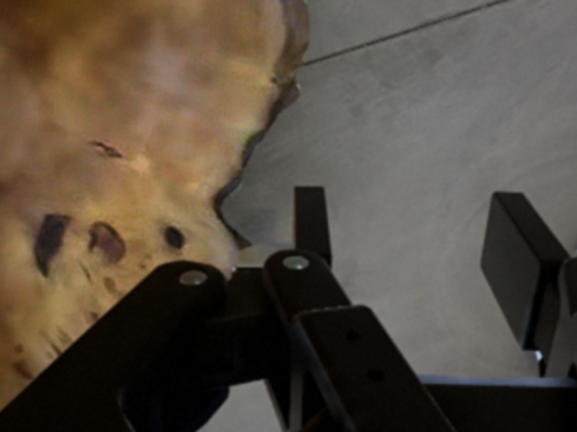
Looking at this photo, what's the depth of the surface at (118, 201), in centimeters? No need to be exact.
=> 22 cm.
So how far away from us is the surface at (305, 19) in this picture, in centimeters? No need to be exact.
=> 18 cm.
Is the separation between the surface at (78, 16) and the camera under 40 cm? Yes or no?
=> Yes.
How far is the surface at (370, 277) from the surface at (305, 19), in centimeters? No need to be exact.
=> 13 cm.
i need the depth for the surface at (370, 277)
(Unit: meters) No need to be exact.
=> 0.28 m.
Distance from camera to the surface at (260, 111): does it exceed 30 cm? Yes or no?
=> No.
